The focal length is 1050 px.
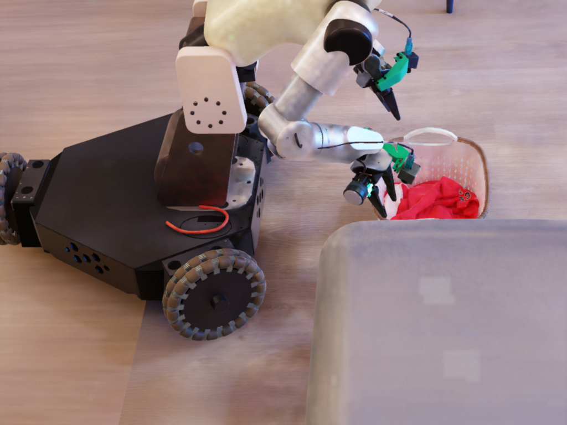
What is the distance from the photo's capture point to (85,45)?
2.932 metres

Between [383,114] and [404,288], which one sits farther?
[383,114]

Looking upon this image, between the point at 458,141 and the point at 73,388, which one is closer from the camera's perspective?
the point at 73,388

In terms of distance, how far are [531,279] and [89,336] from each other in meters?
0.910

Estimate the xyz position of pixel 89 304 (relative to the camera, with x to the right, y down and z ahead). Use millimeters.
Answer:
(-398, 189, 2168)

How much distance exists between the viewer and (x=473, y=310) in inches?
63.03

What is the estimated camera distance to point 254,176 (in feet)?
7.258

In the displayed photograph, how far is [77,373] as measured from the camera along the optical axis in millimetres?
2029

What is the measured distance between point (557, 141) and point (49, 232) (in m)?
1.174

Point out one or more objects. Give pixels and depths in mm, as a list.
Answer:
- laundry basket (460, 144): 2244 mm

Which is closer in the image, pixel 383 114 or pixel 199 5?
pixel 199 5

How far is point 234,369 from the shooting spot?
200.5 centimetres

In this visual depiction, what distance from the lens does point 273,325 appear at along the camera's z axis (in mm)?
2084

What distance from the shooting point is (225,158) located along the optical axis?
2.052 m

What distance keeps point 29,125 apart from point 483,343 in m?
1.512

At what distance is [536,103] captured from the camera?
2.569 meters

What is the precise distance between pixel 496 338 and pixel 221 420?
59.3cm

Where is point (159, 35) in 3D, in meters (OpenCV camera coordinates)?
(-0.347, -0.494, 2.942)
